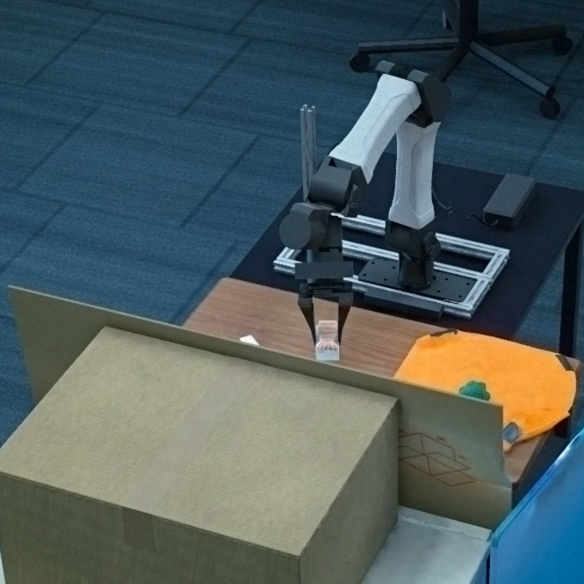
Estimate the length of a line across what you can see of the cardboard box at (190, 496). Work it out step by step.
Physical span ≈ 59.6 cm
Edge pixels: (0, 449), (383, 545)
Span in pixels = sqrt((383 - 0)^2 + (545 - 449)^2) = 395 px
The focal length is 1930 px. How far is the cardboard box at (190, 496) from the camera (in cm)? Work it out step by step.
Distance = focal length * physical span / span in pixels = 1930 * 59.6 / 395 = 291.2 cm
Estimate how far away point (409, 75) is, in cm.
310.8
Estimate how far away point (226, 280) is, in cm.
338.2
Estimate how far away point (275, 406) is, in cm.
287.8
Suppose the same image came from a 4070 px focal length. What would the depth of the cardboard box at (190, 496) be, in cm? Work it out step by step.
Distance = focal length * physical span / span in pixels = 4070 * 59.6 / 395 = 614.1 cm
